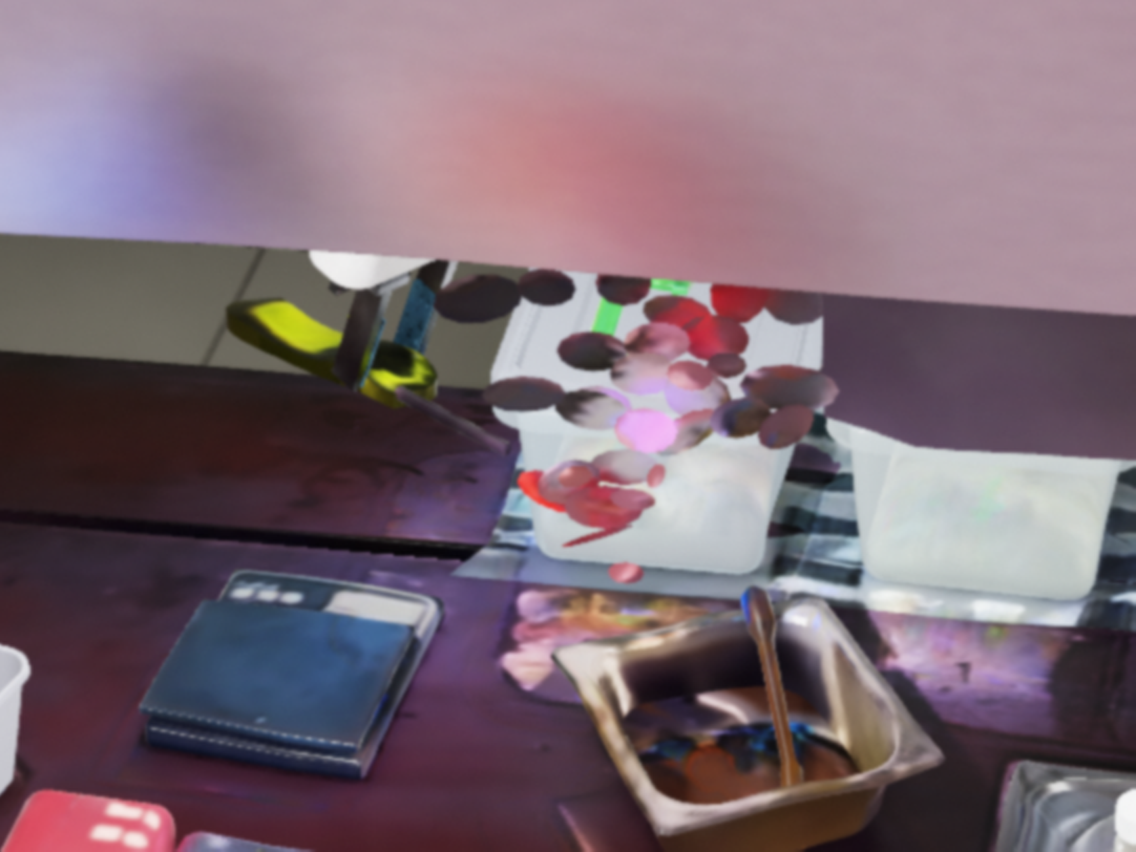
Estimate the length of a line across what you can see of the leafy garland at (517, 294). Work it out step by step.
Physical size: about 6.6 cm
Endpoints: (433, 302), (576, 289)
Apparent size = sqrt((576 - 433)^2 + (302 - 289)^2) = 144 px
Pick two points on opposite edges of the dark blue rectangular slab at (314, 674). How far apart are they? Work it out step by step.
Physical size: about 13.4 cm
Endpoints: (172, 650), (404, 690)
Apparent size = sqrt((404 - 172)^2 + (690 - 650)^2) = 235 px
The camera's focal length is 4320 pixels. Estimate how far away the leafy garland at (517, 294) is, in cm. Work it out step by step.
Depth = focal length * physical size / apparent size = 4320 * 6.6 / 144 = 198.0 cm
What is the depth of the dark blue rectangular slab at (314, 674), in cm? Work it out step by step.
Depth = focal length * physical size / apparent size = 4320 * 13.4 / 235 = 246.3 cm
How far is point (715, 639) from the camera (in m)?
2.401
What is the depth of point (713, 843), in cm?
227.2
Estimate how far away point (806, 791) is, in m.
2.257
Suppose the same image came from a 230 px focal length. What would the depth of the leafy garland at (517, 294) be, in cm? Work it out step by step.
Depth = focal length * physical size / apparent size = 230 * 6.6 / 144 = 10.5 cm
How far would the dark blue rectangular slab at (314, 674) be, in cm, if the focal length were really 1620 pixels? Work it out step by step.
Depth = focal length * physical size / apparent size = 1620 * 13.4 / 235 = 92.4 cm
